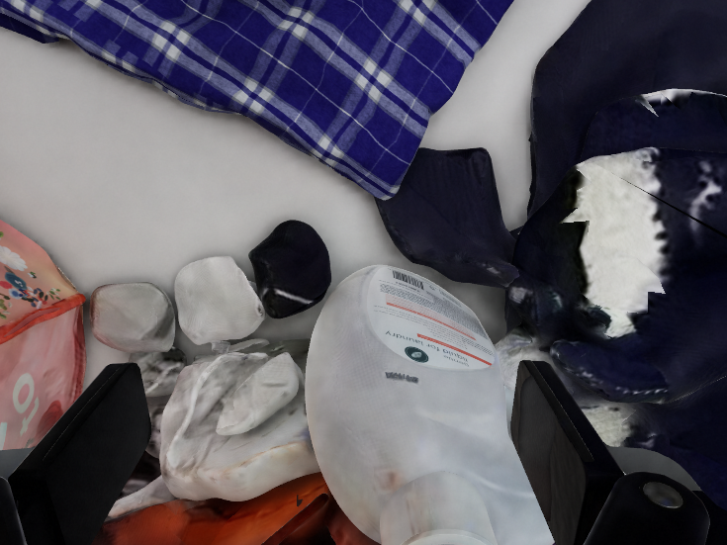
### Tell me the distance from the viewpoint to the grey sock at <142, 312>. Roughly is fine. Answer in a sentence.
I'd estimate 46 cm.

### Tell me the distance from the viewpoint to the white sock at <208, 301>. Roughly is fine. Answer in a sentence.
I'd estimate 45 cm.

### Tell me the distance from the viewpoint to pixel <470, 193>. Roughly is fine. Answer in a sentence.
I'd estimate 42 cm.

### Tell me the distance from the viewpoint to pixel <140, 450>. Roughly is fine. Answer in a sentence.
I'd estimate 11 cm.

